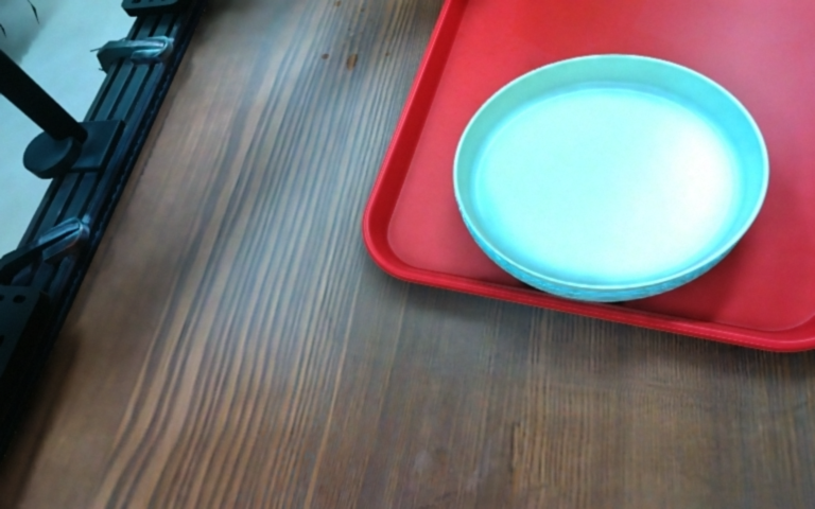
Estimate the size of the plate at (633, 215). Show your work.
Physical size ≈ 18.6 cm
Edge pixels: (453, 172), (769, 172)
Size in pixels = 769 − 453 = 316 px
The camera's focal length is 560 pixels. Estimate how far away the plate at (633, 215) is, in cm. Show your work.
Distance = focal length × physical size / size in pixels = 560 × 18.6 / 316 = 33.0 cm
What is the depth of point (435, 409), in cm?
33.7
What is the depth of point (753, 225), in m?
0.342
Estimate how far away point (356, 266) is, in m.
0.397
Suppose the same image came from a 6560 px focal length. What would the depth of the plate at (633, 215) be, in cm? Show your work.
Distance = focal length × physical size / size in pixels = 6560 × 18.6 / 316 = 386.1 cm
